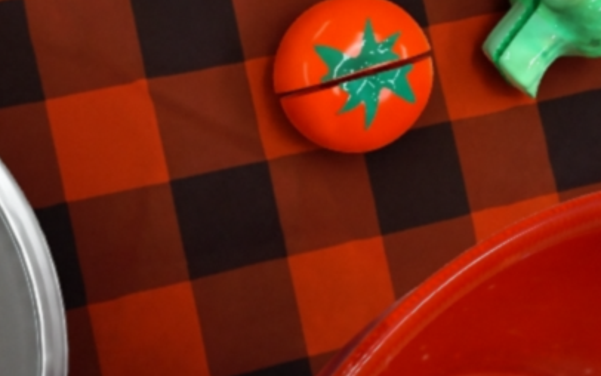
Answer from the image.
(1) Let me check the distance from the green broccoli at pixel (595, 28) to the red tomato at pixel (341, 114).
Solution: 0.105 meters
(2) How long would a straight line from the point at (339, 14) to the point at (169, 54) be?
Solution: 0.072 meters
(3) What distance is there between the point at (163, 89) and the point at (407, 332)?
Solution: 0.240 meters
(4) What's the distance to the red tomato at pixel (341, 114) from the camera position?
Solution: 0.326 meters
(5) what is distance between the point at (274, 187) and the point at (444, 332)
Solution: 0.180 meters
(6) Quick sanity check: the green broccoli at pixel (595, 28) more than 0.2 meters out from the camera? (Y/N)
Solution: Y
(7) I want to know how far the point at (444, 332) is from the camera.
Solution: 0.188 meters
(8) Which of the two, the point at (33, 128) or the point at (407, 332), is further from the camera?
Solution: The point at (33, 128)
